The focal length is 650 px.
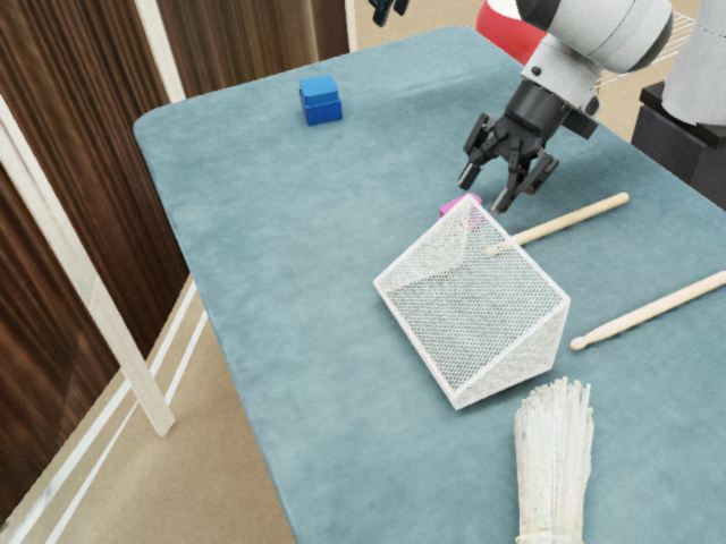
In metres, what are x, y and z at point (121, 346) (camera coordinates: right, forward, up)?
(-0.496, 1.332, -0.153)

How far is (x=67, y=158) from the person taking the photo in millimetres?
1113

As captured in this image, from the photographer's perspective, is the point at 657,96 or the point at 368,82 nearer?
the point at 657,96

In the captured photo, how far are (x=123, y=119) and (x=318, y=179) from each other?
1.621 ft

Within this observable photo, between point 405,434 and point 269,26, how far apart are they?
3.841ft

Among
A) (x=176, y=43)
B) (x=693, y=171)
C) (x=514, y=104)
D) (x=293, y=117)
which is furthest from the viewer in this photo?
(x=176, y=43)

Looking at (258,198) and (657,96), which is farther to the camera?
(657,96)

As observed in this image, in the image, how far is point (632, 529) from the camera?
2.015 ft

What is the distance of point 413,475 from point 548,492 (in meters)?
0.141

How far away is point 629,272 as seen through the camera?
2.757 feet

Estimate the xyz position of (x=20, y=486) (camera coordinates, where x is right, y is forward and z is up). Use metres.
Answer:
(-0.623, 1.179, -0.391)

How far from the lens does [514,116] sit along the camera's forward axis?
845 millimetres

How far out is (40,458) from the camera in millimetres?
1204

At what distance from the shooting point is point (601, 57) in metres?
0.735

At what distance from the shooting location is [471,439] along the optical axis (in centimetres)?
69.1

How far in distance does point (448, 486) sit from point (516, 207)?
0.446 m

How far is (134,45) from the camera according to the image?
1.299 m

